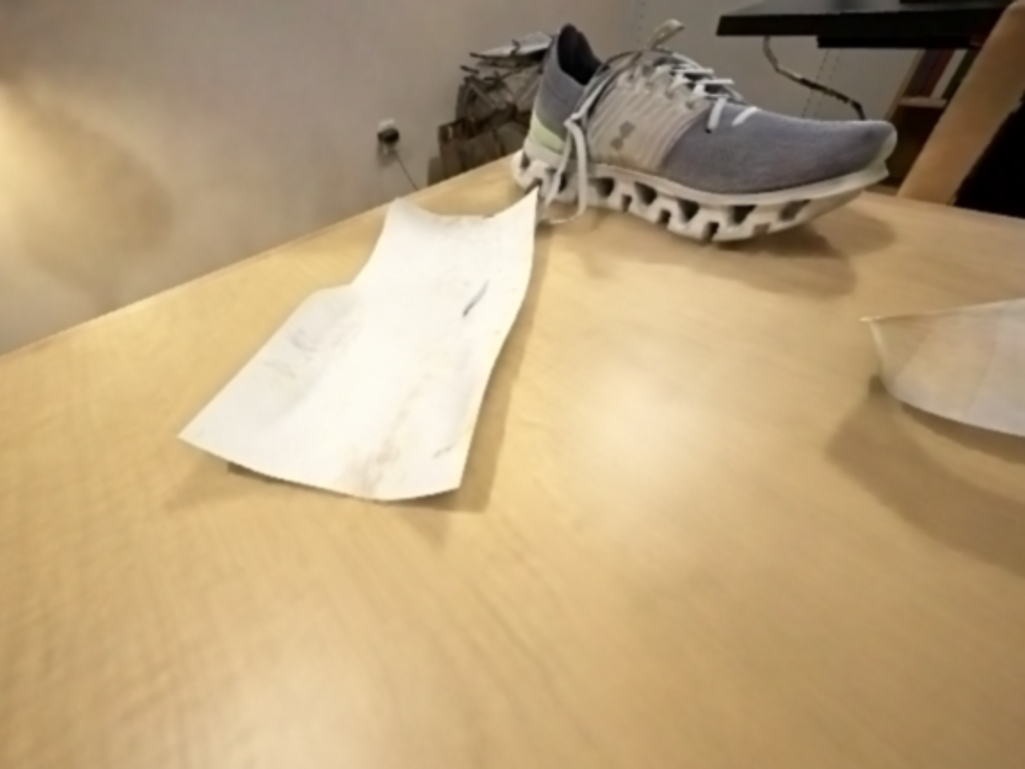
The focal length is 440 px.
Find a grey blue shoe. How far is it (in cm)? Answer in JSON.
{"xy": [669, 120], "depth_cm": 29.4}
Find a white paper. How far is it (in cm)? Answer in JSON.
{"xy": [324, 401], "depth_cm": 23.2}
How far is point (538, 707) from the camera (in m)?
0.13
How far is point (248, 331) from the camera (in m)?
0.29
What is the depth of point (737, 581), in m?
0.15
